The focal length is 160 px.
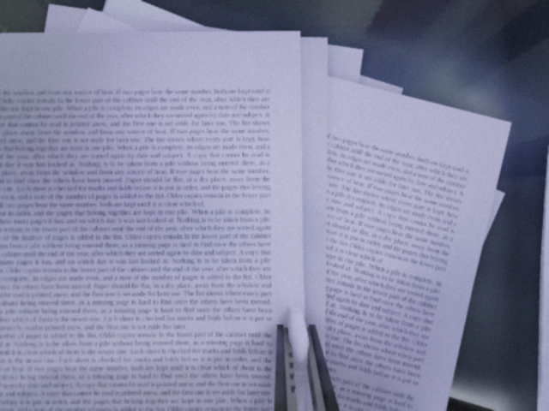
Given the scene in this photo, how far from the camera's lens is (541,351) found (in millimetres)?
109

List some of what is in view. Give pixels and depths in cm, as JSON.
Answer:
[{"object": "white printed sheet", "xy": [316, 223], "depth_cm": 10.0}]

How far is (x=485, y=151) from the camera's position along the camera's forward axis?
0.103 m

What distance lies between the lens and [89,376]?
0.097 m

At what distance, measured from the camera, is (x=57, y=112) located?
98 millimetres

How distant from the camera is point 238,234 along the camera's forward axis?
0.319ft

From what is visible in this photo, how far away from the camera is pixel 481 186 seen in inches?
4.04

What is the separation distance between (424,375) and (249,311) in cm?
11.6

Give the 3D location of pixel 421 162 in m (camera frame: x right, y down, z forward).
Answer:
(0.093, -0.027, 0.103)

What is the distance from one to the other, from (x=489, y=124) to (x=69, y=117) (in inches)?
10.19

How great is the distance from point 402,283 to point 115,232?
17.8 centimetres

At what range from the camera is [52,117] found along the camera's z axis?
0.322 ft

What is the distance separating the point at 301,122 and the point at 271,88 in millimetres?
27

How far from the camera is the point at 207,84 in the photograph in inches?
3.89

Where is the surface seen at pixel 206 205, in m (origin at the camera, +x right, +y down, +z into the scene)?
(-0.041, 0.000, 0.097)
